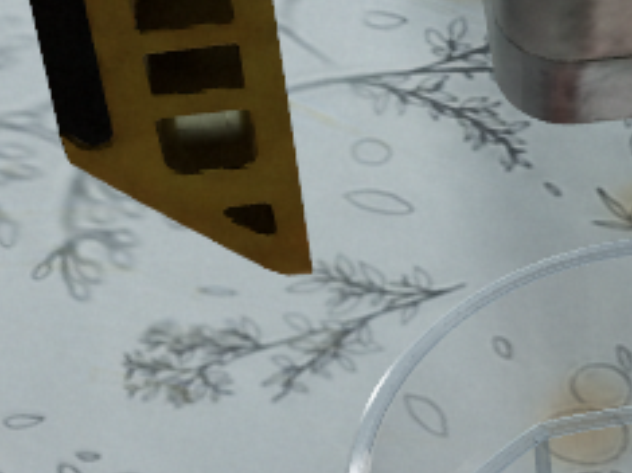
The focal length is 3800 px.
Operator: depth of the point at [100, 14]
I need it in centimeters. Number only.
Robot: 40.5
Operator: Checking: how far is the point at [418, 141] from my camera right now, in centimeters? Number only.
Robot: 62.8
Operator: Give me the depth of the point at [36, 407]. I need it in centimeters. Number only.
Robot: 59.4
